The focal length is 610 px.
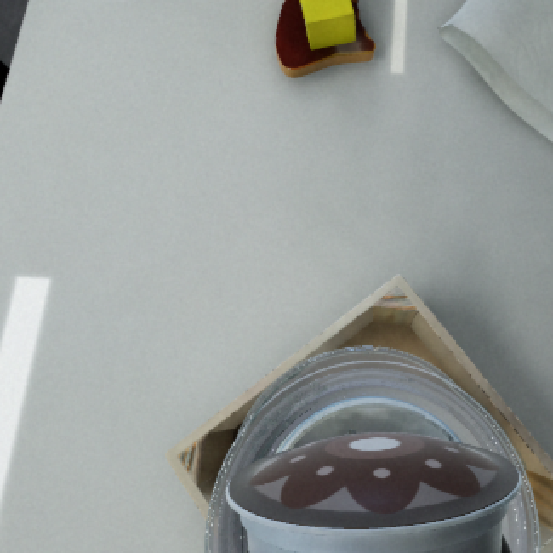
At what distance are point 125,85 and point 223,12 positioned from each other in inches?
3.20

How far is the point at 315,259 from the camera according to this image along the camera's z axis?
0.362m

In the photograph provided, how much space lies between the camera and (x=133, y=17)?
1.358ft

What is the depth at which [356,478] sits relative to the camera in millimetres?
96

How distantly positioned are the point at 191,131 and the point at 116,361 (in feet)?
0.470

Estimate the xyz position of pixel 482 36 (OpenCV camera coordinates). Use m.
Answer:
(0.124, -0.145, 0.344)

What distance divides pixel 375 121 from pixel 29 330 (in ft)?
0.773

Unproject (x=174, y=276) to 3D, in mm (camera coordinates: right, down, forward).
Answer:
(-57, -2, 372)

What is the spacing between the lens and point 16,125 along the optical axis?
1.339 ft

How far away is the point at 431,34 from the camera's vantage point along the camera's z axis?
381 millimetres

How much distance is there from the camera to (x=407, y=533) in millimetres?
85

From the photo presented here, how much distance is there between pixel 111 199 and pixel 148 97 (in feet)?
0.232

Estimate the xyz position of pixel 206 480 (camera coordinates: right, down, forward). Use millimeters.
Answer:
(-29, 91, 301)

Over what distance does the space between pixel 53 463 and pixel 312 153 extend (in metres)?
0.222

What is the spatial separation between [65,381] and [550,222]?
291 mm

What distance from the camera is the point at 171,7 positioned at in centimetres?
41.2

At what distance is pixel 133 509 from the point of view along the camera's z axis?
35.0 centimetres

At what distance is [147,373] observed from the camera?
36.3 cm
